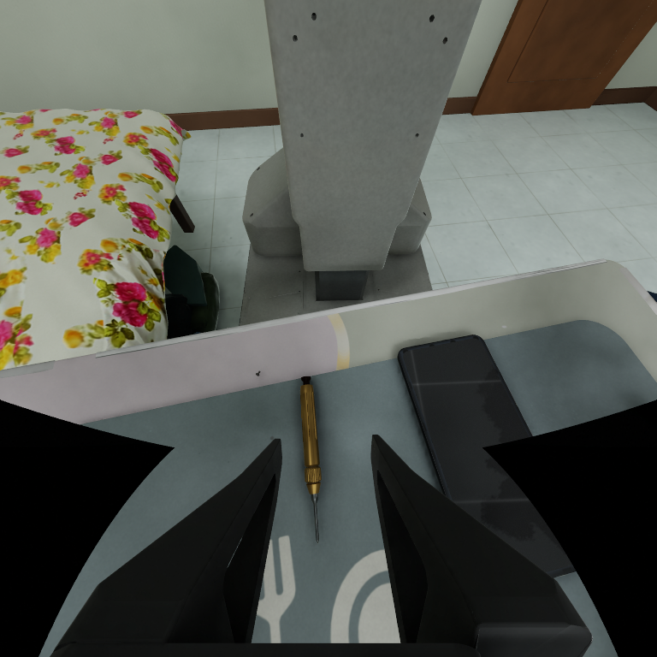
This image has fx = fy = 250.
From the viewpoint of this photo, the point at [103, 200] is 541mm away.
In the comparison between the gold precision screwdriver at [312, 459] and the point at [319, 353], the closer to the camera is the gold precision screwdriver at [312, 459].
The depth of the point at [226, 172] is 1257mm.
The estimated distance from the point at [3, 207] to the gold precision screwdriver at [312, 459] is 826mm.
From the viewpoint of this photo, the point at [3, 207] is 520mm away.
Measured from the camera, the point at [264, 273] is 679mm away.
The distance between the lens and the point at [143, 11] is 1038mm.
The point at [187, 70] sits 1209mm from the camera.
